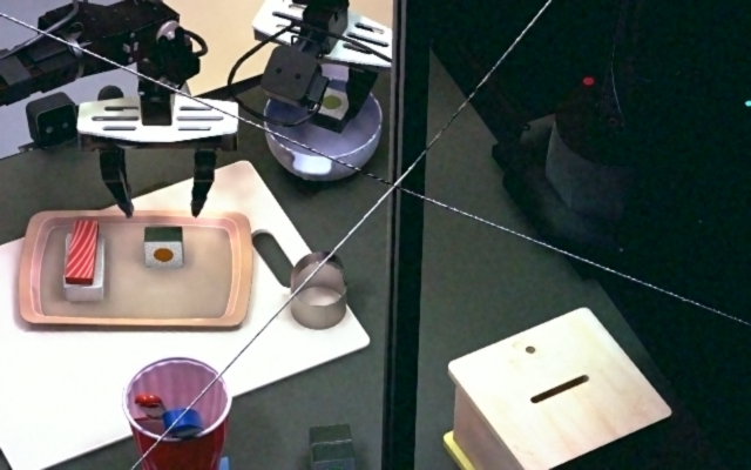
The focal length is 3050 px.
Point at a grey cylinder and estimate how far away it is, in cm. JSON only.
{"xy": [331, 314], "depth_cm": 290.5}
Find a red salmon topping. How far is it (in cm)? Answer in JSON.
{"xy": [82, 255], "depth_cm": 293.1}
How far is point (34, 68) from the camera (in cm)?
268.3
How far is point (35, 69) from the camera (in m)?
2.68
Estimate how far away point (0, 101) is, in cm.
265.7
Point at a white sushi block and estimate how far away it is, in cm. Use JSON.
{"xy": [72, 293], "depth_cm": 292.4}
